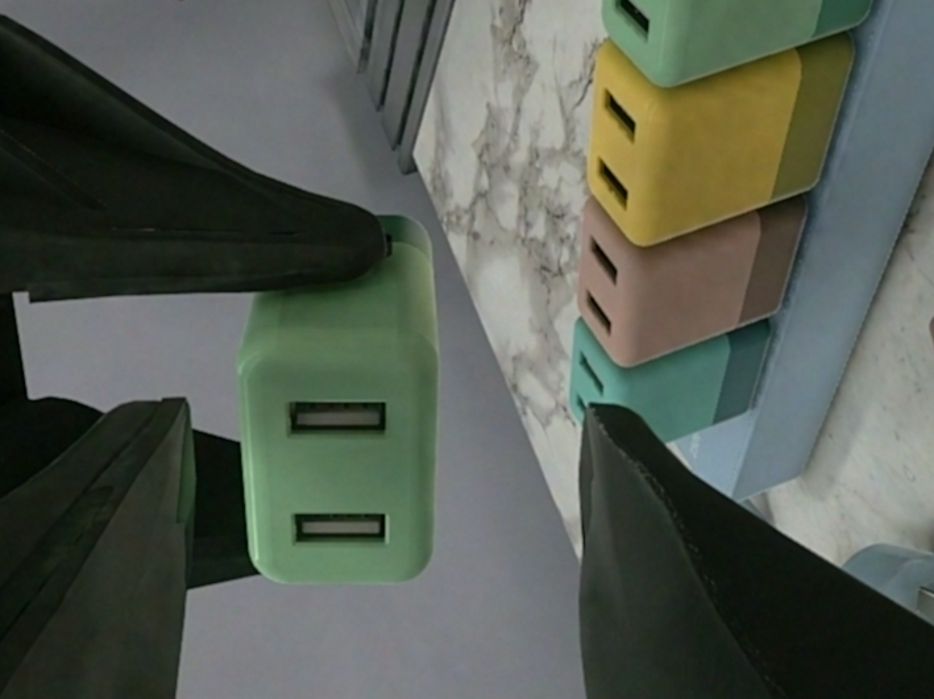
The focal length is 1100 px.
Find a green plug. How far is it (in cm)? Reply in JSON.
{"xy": [372, 465], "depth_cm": 14.7}
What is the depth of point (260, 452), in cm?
14.6
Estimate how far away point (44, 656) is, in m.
0.082
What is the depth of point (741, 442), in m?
0.323
